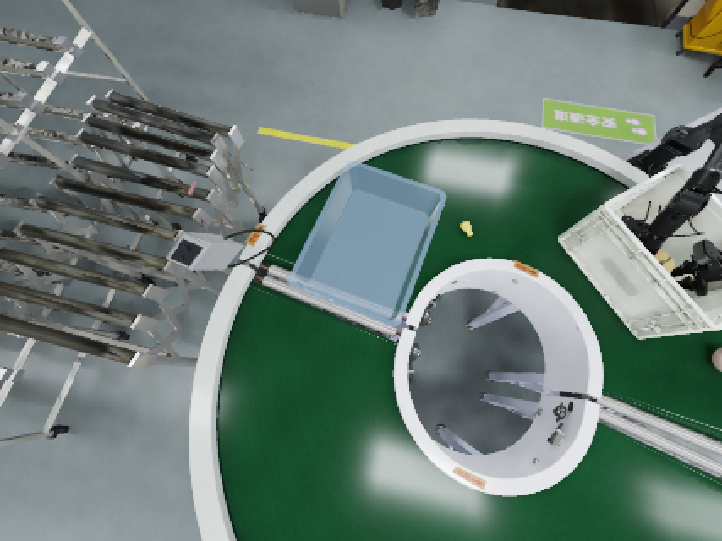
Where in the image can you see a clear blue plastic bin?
(377, 227)

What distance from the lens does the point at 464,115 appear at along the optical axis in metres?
2.238

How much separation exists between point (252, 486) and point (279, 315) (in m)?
0.467

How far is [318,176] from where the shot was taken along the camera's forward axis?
43.14 inches

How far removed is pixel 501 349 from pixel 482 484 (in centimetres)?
104.4

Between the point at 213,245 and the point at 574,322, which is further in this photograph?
the point at 574,322

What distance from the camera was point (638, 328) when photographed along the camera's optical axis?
897 millimetres

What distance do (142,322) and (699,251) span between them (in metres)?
1.716

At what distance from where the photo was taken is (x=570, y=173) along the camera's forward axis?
1117 millimetres

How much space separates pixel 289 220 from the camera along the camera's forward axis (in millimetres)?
1076

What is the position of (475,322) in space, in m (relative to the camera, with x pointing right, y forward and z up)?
(0.621, 1.600, -0.277)

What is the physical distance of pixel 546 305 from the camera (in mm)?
999

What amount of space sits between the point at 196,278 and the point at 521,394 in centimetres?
173.1

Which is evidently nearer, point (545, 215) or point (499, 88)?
point (545, 215)

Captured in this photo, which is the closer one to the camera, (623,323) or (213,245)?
(213,245)

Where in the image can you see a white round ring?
(535, 296)

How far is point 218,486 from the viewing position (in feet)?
2.668

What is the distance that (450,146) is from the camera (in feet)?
3.836

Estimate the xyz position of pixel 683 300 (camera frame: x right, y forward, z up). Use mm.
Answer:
(826, 744, -76)
